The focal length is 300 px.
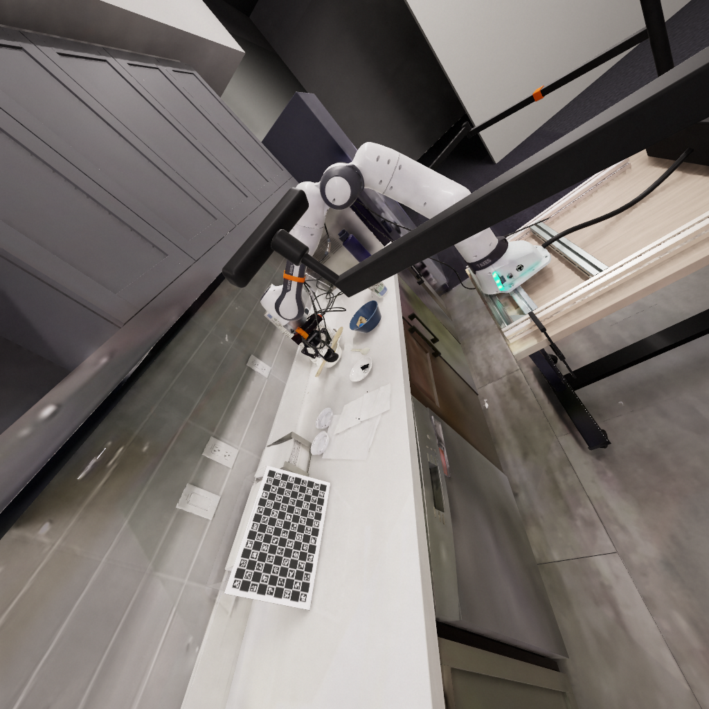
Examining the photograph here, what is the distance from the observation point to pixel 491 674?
62.7 cm

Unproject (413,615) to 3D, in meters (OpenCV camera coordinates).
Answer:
(0.110, 0.485, 0.551)

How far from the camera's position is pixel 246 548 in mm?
749

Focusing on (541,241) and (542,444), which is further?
(542,444)

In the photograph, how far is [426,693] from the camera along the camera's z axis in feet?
1.549

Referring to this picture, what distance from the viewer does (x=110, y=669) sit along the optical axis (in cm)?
63.4

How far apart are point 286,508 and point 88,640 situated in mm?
461

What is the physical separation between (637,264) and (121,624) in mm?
1489

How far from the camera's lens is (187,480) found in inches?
36.43

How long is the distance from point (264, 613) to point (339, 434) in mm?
527

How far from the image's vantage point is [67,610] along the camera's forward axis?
0.632 metres

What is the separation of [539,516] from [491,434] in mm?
435

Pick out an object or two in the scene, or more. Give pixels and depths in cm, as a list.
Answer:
- white paper (370, 406): 102.1 cm
- blue bowl (372, 311): 145.4 cm
- paper napkin (347, 442): 100.4 cm
- dishwasher door (480, 498): 96.9 cm

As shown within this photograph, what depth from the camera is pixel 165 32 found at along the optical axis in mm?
1525

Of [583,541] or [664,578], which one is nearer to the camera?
[664,578]

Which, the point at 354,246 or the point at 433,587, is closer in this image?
the point at 433,587

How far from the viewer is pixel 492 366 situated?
72.96 inches

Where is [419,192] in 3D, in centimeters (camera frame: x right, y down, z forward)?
(18.1, -45.0, 82.3)
